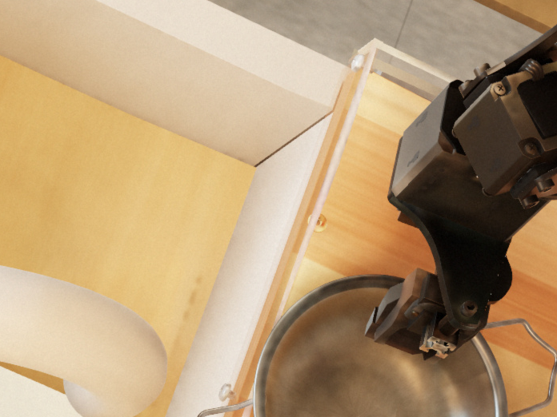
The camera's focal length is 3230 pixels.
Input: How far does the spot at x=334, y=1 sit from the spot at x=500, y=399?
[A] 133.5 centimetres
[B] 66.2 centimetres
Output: [B]
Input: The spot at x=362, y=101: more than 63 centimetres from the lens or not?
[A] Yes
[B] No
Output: [A]
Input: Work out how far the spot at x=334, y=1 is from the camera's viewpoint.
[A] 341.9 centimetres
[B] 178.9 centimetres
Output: [B]
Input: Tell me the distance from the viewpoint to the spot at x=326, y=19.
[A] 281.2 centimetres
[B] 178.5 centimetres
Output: [B]
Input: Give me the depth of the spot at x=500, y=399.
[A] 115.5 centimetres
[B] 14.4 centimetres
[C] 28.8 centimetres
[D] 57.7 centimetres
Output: [A]
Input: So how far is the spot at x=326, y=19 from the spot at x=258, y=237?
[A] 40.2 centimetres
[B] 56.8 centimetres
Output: [B]
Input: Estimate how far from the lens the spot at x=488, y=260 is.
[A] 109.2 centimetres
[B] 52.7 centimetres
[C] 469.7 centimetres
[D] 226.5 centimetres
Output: [A]
